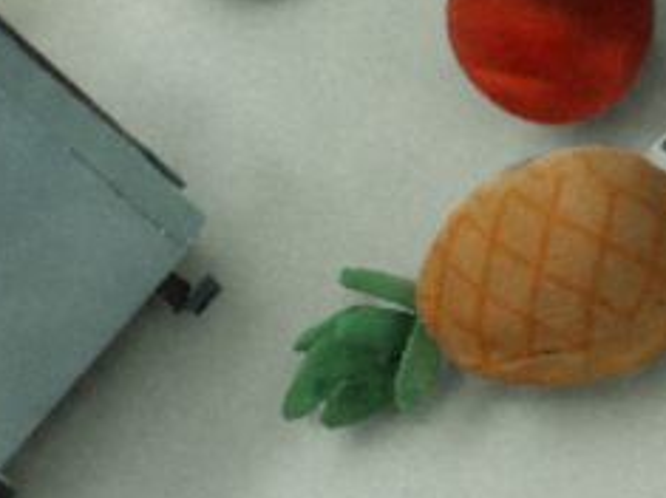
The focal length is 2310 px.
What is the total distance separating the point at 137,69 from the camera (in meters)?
1.11

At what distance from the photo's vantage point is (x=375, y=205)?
975 mm

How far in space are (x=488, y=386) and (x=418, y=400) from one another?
1.18 inches

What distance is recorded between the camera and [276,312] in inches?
38.38

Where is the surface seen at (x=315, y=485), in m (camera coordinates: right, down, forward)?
(-0.007, 0.094, 0.914)

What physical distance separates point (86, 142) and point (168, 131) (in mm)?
150

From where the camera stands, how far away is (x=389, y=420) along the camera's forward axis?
35.85 inches

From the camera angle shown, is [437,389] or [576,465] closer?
[576,465]

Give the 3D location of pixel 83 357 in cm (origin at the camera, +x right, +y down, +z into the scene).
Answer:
(-10.5, 4.6, 97.2)

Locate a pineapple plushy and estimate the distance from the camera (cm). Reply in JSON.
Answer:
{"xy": [607, 295], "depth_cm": 81.2}

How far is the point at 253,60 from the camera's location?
1.06 m

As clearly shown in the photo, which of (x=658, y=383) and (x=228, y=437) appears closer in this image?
(x=658, y=383)

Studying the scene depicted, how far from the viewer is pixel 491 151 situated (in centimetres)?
95.4

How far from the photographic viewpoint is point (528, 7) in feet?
2.89

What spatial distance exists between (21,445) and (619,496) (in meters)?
0.30

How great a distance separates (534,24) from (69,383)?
0.829 ft

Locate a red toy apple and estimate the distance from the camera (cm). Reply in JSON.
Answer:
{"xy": [528, 38], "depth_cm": 88.4}

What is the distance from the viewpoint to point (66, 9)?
3.823ft
